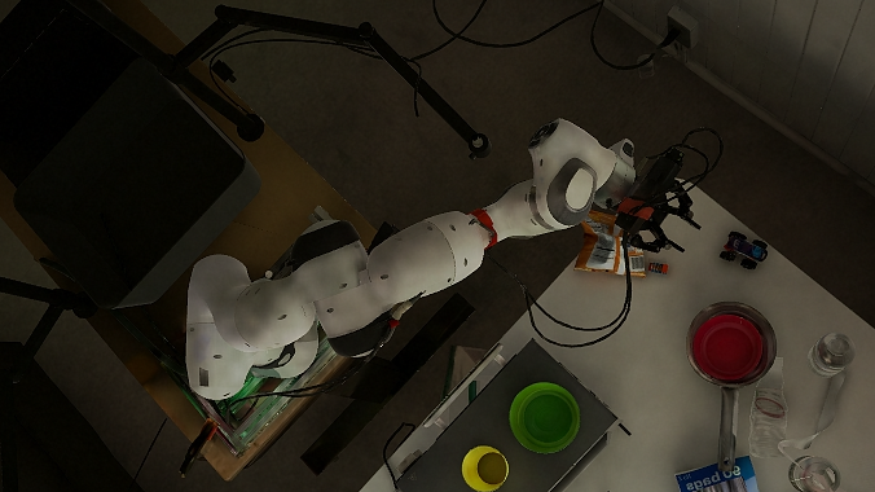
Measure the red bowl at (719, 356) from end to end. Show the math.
Physical span: about 11.9 cm
Edges: (704, 323), (751, 371)
Span in pixels = sqrt((751 - 704)^2 + (371 - 323)^2) = 67 px
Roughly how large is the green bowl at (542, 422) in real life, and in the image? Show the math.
Physical span: about 12.1 cm
Edges: (508, 417), (579, 417)
Span in pixels = 579 - 508 = 71 px
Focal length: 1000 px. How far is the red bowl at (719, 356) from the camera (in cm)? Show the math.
Distance = focal length * physical span / span in pixels = 1000 * 11.9 / 67 = 177.6 cm
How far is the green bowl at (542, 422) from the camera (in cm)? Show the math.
Distance = focal length * physical span / span in pixels = 1000 * 12.1 / 71 = 170.4 cm
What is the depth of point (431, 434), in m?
1.982
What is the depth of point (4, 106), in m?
2.171
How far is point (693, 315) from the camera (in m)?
1.878
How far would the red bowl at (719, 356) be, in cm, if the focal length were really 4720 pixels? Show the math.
Distance = focal length * physical span / span in pixels = 4720 * 11.9 / 67 = 838.3 cm
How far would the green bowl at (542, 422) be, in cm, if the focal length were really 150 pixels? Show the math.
Distance = focal length * physical span / span in pixels = 150 * 12.1 / 71 = 25.6 cm
